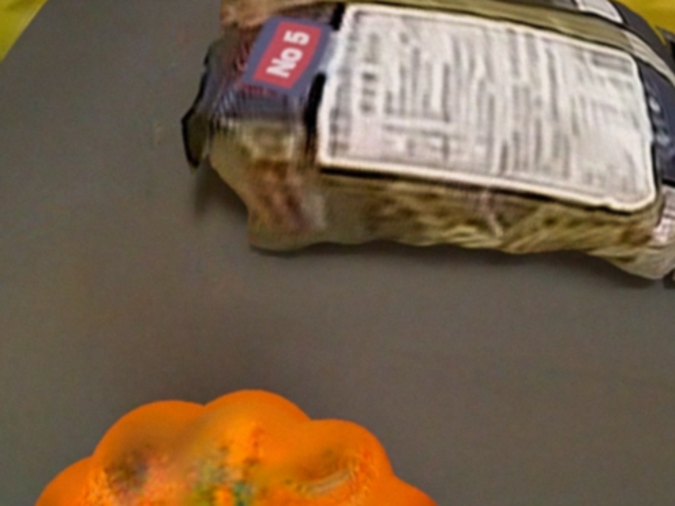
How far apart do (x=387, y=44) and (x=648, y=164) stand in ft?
0.283

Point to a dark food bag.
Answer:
(385, 128)

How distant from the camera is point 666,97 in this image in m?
0.162

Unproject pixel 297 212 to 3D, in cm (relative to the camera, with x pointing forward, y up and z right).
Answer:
(15.9, 1.2, -1.2)

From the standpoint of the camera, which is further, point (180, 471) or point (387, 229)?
point (387, 229)

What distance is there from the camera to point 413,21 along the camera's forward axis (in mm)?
151

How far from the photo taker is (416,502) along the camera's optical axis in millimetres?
77

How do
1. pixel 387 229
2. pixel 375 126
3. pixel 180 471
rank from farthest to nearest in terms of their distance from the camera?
1. pixel 387 229
2. pixel 375 126
3. pixel 180 471

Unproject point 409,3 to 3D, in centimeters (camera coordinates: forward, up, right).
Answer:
(15.6, 7.9, 2.3)

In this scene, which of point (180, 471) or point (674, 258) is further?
point (674, 258)

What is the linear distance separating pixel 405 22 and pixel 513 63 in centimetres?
3.4

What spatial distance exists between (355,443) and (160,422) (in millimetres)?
32

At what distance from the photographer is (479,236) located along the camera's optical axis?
16.2cm

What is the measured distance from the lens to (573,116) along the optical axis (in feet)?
0.485

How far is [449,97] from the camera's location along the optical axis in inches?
5.66

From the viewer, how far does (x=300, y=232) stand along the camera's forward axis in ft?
0.538

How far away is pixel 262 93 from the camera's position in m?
0.160

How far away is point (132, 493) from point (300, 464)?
2.5 centimetres
